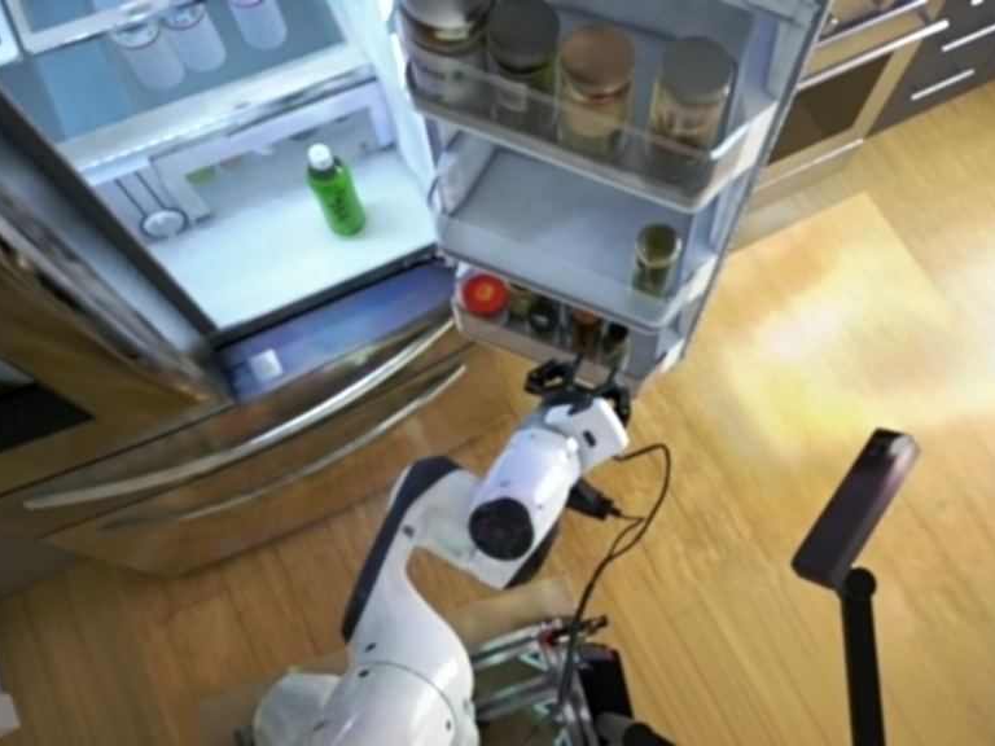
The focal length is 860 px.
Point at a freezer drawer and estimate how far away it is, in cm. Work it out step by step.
Location: (218, 513)
Opposite edges: (106, 560), (501, 383)
Span in the image = √((501 − 106)² + (560 − 383)²) = 433 px
Physical span ≈ 88.5 cm
Depth = focal length × physical span / span in the image = 860 × 88.5 / 433 = 175.8 cm
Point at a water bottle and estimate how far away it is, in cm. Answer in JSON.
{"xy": [137, 47], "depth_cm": 120.4}
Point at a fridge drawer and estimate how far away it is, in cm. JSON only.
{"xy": [343, 330], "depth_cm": 144.0}
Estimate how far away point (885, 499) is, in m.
0.81
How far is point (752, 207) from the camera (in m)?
2.47
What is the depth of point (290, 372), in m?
1.41
